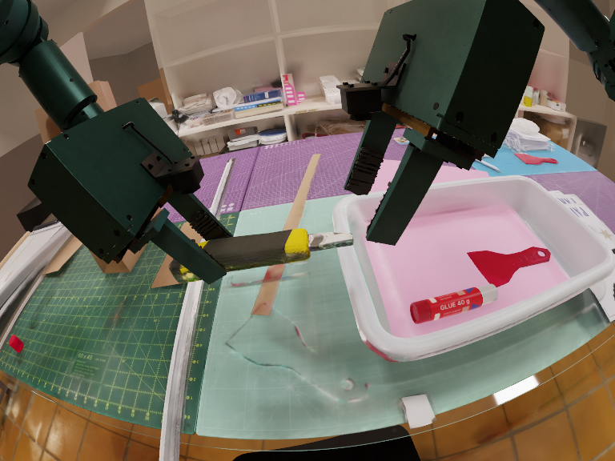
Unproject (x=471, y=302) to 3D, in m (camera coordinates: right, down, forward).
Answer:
(0.192, 0.085, 0.266)

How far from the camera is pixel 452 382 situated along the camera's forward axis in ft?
0.748

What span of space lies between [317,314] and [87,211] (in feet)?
0.931

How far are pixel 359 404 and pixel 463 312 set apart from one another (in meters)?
0.162

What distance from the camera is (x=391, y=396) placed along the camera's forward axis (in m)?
0.233

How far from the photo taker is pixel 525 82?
0.298 feet

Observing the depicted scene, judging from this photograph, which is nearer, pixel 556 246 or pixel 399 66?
pixel 399 66

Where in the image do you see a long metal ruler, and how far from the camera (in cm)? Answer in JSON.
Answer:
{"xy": [175, 387], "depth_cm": 26.1}

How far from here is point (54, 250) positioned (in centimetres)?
54.7

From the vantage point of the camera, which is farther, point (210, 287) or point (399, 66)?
point (210, 287)

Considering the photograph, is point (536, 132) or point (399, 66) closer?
point (399, 66)

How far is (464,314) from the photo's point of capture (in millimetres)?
279

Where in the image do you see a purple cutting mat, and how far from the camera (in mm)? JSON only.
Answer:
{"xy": [283, 170], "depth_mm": 718}

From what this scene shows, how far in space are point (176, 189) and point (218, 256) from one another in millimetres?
75

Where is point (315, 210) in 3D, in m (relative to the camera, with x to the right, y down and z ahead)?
(0.017, -0.039, 0.532)

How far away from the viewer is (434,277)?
1.101 ft

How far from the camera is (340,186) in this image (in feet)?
1.965

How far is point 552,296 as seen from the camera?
194 mm

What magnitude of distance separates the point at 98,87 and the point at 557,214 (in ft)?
2.711
